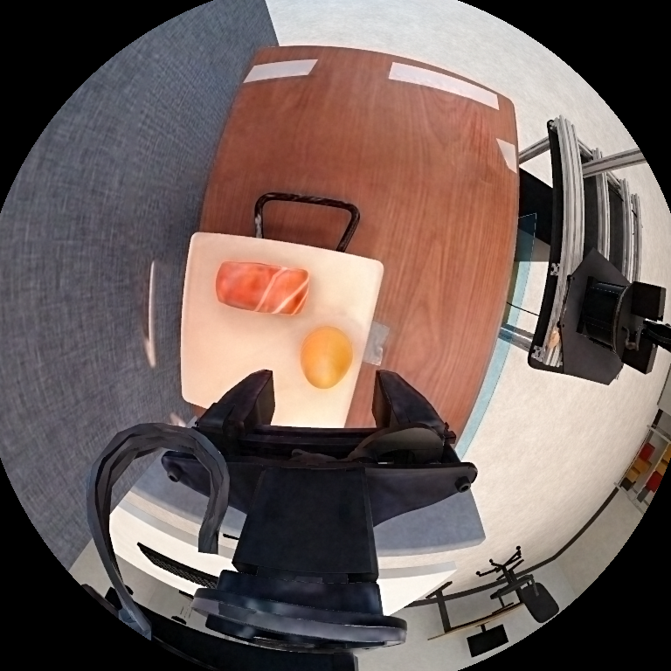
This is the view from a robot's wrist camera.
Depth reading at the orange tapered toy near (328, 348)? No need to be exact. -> 14 cm.
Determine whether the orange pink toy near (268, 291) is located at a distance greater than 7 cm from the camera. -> Yes.
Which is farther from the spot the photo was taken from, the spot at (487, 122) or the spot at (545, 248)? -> The spot at (545, 248).
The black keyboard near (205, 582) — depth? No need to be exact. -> 35 cm.
